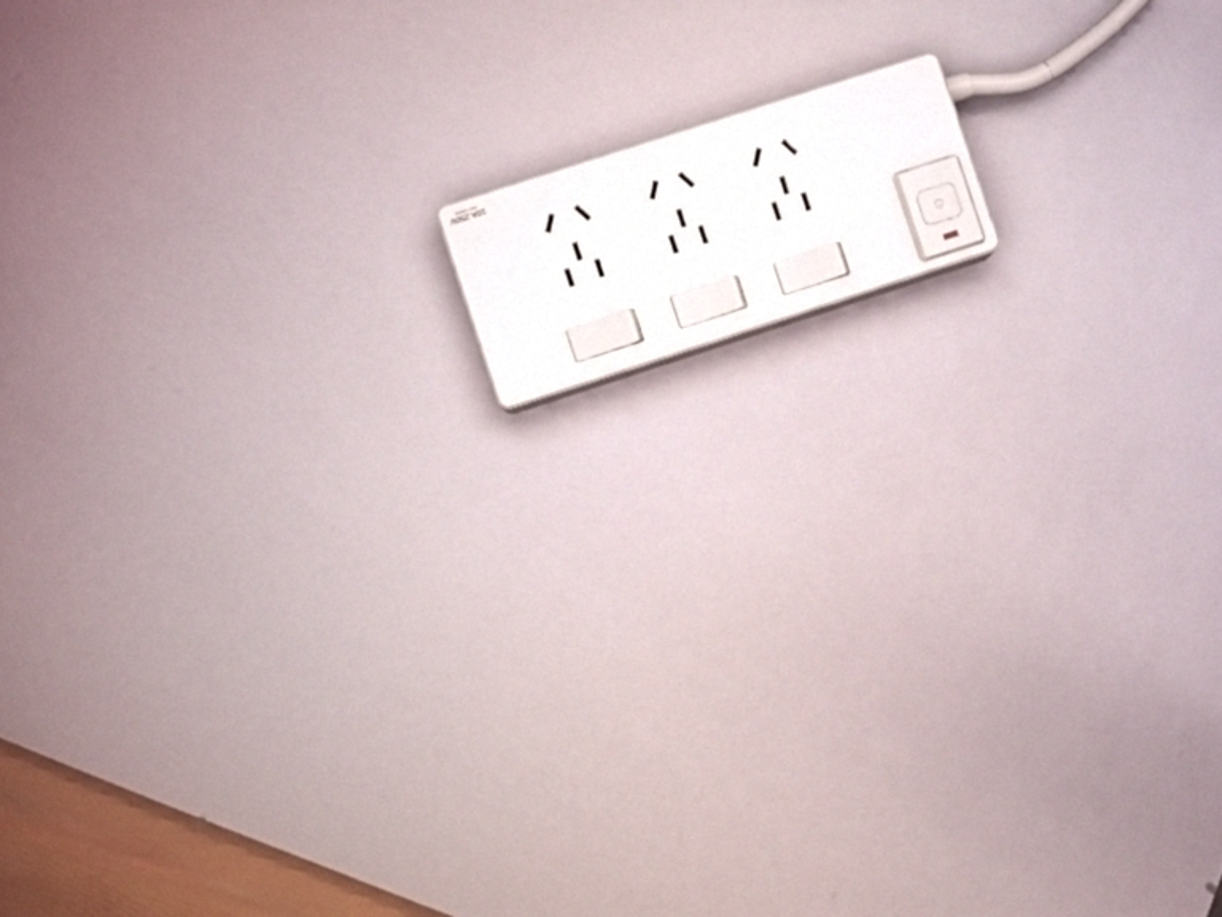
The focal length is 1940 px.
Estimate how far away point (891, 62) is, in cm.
82.7
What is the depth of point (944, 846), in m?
0.815
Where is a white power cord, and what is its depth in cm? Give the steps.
Position in the image: (1035, 78)
Edge pixels: (974, 95), (1134, 17)
Apparent span = sqrt((1134 - 974)**2 + (95 - 17)**2) = 178 px
Physical span ~ 7.9 cm
Depth = focal length * physical span / apparent span = 1940 * 7.9 / 178 = 86.1 cm
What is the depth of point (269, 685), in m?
0.796
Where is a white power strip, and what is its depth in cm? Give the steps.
Position in the image: (745, 269)
Edge pixels: (468, 313), (968, 150)
Apparent span = sqrt((968 - 468)**2 + (313 - 150)**2) = 526 px
Physical span ~ 21.6 cm
Depth = focal length * physical span / apparent span = 1940 * 21.6 / 526 = 79.7 cm
